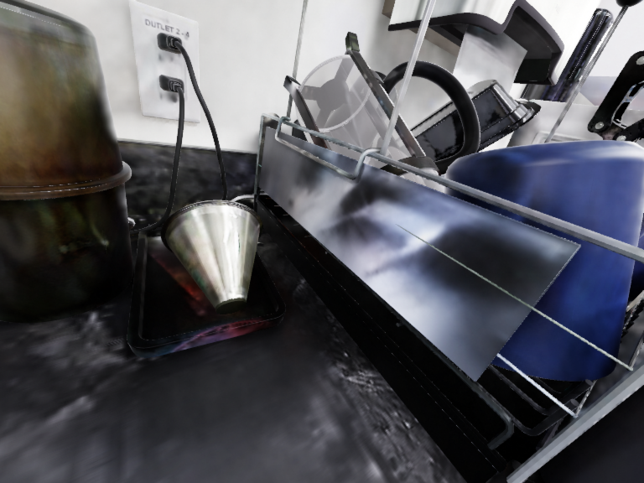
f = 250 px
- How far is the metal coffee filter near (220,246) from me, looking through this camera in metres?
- 0.23 metres
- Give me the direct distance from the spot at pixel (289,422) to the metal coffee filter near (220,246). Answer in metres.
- 0.15 metres
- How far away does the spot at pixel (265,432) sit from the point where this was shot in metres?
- 0.16 metres
